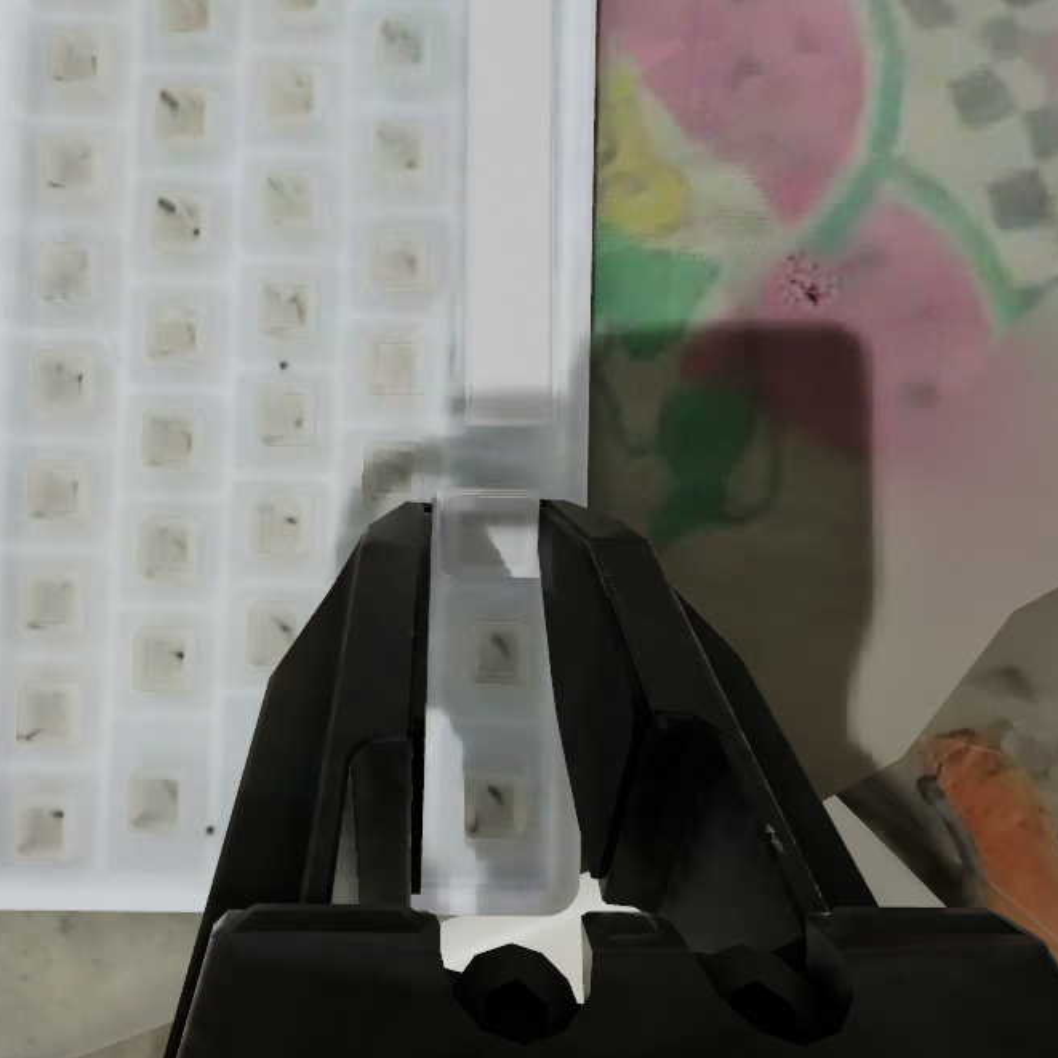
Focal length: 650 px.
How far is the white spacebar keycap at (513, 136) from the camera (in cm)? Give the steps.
True size ~ 1.6 cm
Opposite edges: (467, 136), (553, 137)
Size in the image = sqrt((553 - 467)**2 + (137 - 136)**2) = 86 px
Distance from the camera = focal length * true size / size in the image = 650 * 1.6 / 86 = 12.1 cm
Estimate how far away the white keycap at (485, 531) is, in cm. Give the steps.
True size ~ 1.6 cm
Opposite edges: (437, 530), (537, 533)
Size in the image = sqrt((537 - 437)**2 + (533 - 530)**2) = 100 px
Distance from the camera = focal length * true size / size in the image = 650 * 1.6 / 100 = 10.4 cm
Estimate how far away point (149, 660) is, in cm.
11.6
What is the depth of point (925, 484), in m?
0.121
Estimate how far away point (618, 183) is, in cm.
12.8
